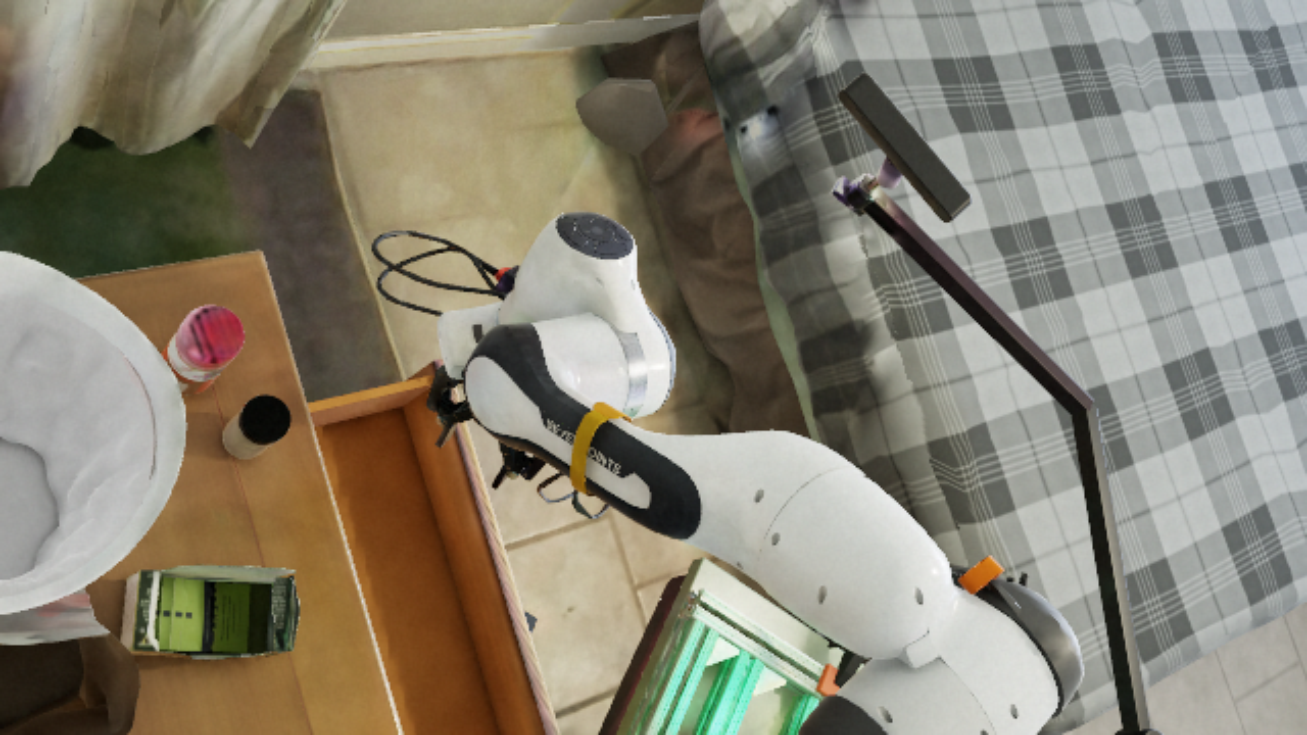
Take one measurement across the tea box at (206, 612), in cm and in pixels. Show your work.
Actual size: about 15.3 cm
Edges: (122, 612), (300, 612)
Apparent size = 300 - 122 = 178 px
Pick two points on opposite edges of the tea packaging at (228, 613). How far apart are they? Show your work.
Actual size: about 6.1 cm
Edges: (227, 651), (230, 584)
Apparent size = sqrt((230 - 227)^2 + (651 - 584)^2) = 67 px
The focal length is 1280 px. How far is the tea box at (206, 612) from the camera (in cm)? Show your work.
Depth = focal length * actual size / apparent size = 1280 * 15.3 / 178 = 110.0 cm
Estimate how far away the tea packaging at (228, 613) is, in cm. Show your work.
Depth = focal length * actual size / apparent size = 1280 * 6.1 / 67 = 116.5 cm
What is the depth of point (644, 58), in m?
2.575
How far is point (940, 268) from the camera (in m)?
1.422
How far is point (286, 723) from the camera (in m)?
1.200
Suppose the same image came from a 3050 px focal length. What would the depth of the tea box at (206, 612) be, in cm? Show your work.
Depth = focal length * actual size / apparent size = 3050 * 15.3 / 178 = 262.2 cm
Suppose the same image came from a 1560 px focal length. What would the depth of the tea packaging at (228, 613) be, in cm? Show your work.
Depth = focal length * actual size / apparent size = 1560 * 6.1 / 67 = 142.0 cm
